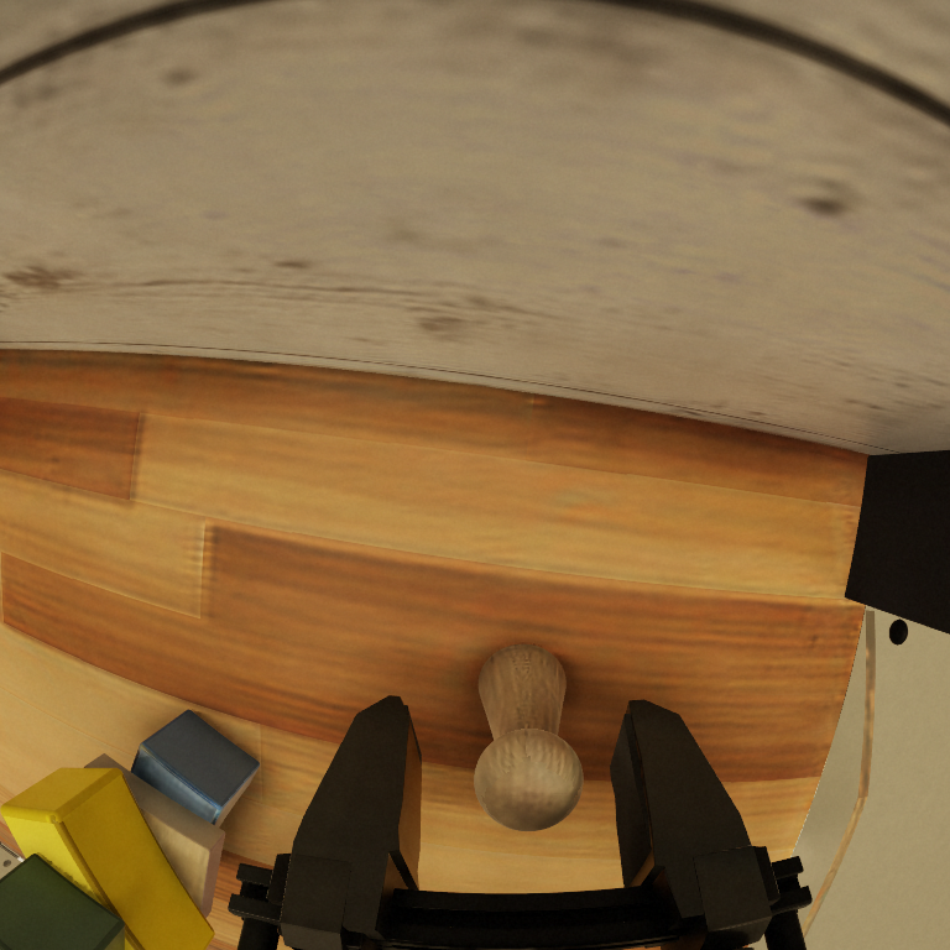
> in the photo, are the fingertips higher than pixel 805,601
no
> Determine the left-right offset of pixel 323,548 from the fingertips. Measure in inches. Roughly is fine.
2 inches left
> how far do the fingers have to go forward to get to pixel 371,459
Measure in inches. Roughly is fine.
about 2 inches
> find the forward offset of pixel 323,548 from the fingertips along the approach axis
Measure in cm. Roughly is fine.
about 5 centimeters
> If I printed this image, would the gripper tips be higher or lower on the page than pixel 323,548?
lower
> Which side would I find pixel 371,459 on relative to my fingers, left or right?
left
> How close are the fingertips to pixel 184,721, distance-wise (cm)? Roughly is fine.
about 11 centimeters
